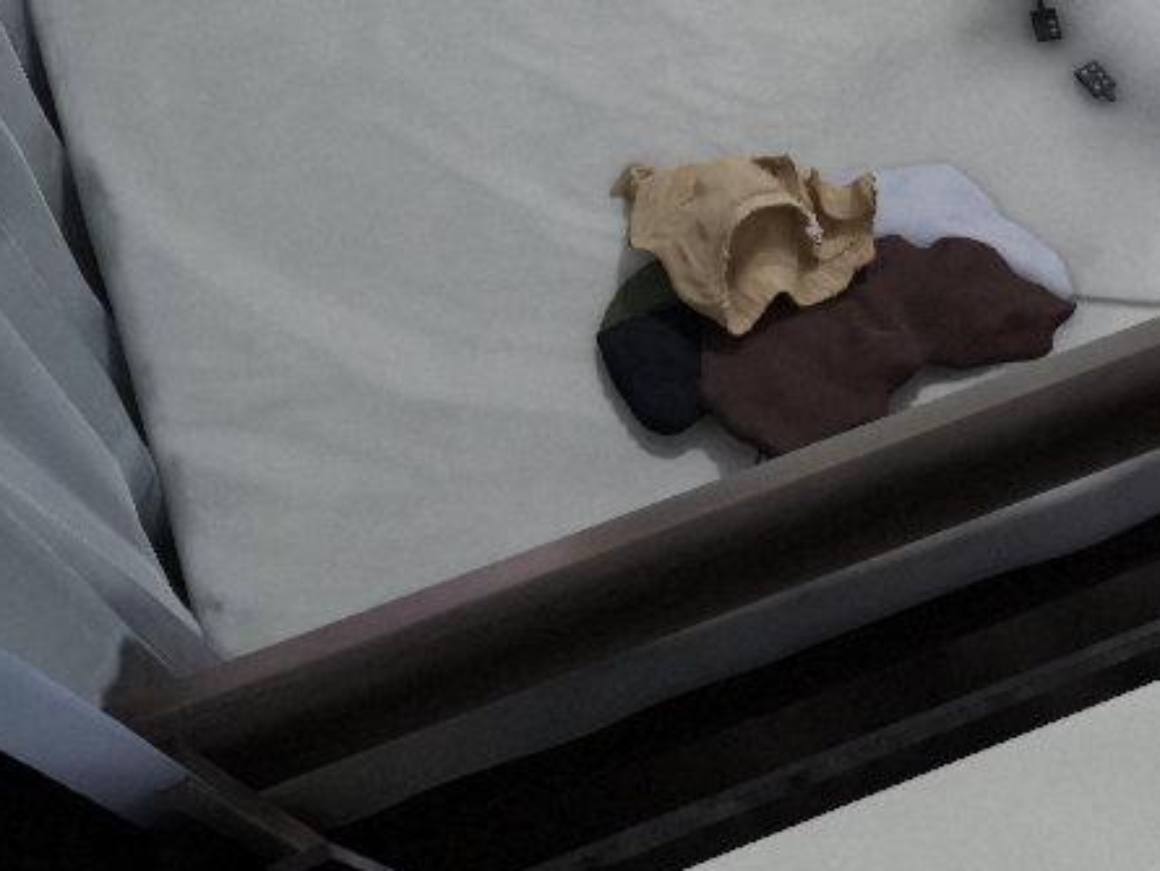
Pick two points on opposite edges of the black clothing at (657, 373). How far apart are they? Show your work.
Actual size ≈ 9.9 cm
Edges: (615, 388), (700, 360)
Size in the image = √((700 - 615)² + (388 - 360)²) = 89 px
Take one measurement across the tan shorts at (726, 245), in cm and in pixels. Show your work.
Actual size ≈ 25.7 cm
Edges: (636, 249), (870, 239)
Size in the image = √((870 - 636)² + (249 - 239)²) = 234 px
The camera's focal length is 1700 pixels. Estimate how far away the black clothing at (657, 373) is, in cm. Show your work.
Distance = focal length · actual size / size in the image = 1700 · 9.9 / 89 = 189.1 cm
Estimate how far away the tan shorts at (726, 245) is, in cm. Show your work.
Distance = focal length · actual size / size in the image = 1700 · 25.7 / 234 = 186.7 cm
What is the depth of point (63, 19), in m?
2.116
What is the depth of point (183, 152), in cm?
203.2
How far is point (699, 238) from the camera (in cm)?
184.0
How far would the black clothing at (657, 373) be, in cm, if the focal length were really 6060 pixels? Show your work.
Distance = focal length · actual size / size in the image = 6060 · 9.9 / 89 = 674.1 cm
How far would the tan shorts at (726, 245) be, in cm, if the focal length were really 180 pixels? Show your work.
Distance = focal length · actual size / size in the image = 180 · 25.7 / 234 = 19.8 cm
